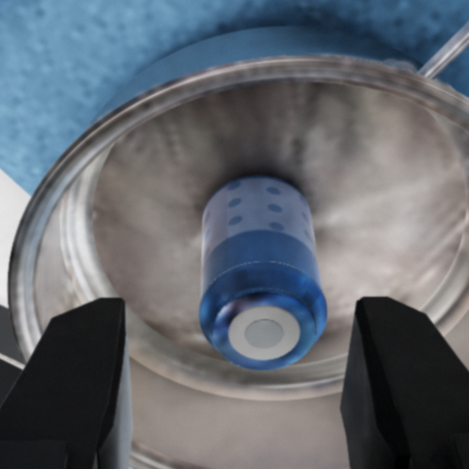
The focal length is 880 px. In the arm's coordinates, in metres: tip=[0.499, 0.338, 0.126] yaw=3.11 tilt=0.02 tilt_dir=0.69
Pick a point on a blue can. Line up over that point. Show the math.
Blue can: at (261, 223)
Spot straight below the gripper: (234, 230)
Offset right in the picture: about 0.005 m
Offset up in the picture: about 0.013 m
Picture right, in the arm's axes = (cos(yaw), sin(yaw)) = (cos(3.11), sin(3.11)) = (-1.000, 0.032)
Picture up, in the arm's axes = (-sin(yaw), cos(yaw)) = (-0.032, -1.000)
Move = offset right * picture right + offset up * picture up = 0.005 * (-1.000, 0.032) + 0.013 * (-0.032, -1.000) = (-0.005, -0.013) m
Target = tip + move = (0.499, 0.338) + (-0.005, -0.013) = (0.494, 0.325) m
Distance to move = sqrt((-0.005)^2 + (-0.013)^2) = 0.014 m
Lined up already (within 0.02 m)? 0.014 < 0.02, so yes
